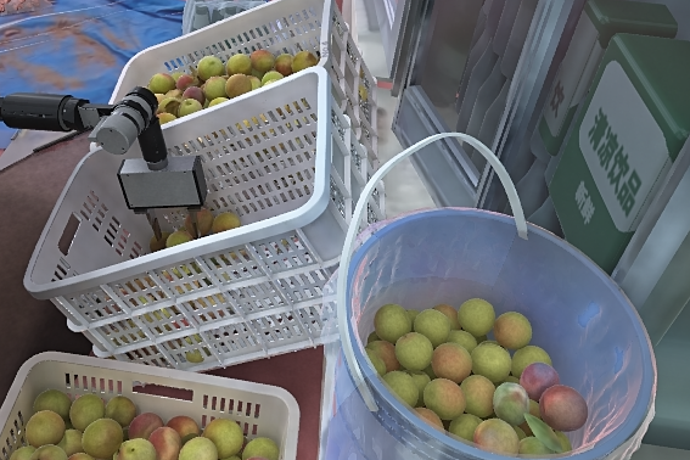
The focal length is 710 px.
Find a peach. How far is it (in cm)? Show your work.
Position in the image: (386, 323)
Opposite edges: (378, 336), (405, 310)
Apparent size = sqrt((405 - 378)^2 + (336 - 310)^2) = 37 px
True size: about 4.7 cm
Distance from the camera = focal length * true size / apparent size = 710 * 4.7 / 37 = 90.2 cm
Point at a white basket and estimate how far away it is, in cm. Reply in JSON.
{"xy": [319, 219], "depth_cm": 96.4}
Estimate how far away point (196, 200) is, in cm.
126.5
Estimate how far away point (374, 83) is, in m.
1.588
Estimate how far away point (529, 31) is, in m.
1.049
